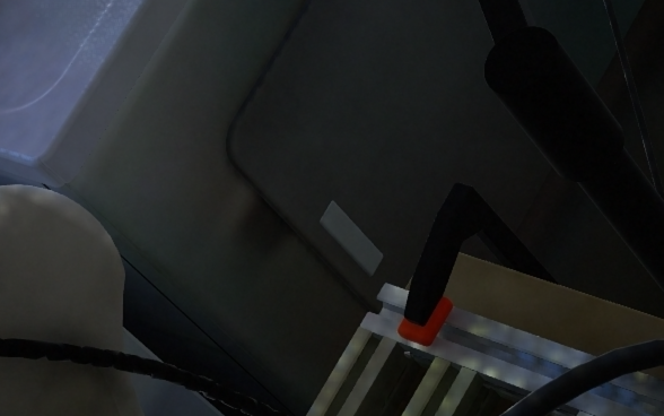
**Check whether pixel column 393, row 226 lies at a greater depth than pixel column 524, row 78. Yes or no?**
Yes

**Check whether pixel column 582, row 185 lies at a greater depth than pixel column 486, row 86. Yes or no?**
No

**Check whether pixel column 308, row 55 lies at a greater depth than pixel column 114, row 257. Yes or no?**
Yes

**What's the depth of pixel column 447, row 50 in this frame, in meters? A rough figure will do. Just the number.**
2.0

